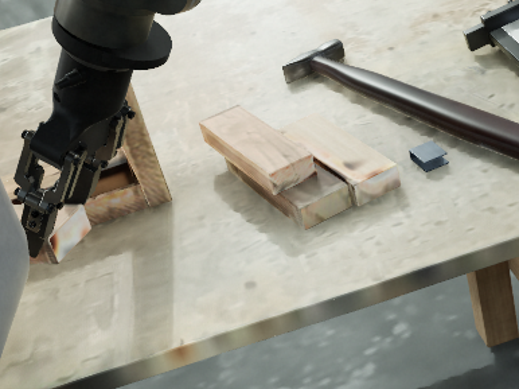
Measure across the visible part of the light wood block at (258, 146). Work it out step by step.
Real size ≈ 5.2 cm
Edges: (241, 170), (273, 128)
Size in pixels = √((273 − 241)² + (170 − 128)²) = 53 px
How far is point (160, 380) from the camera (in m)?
1.962
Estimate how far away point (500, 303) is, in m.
1.815
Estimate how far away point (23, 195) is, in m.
0.700
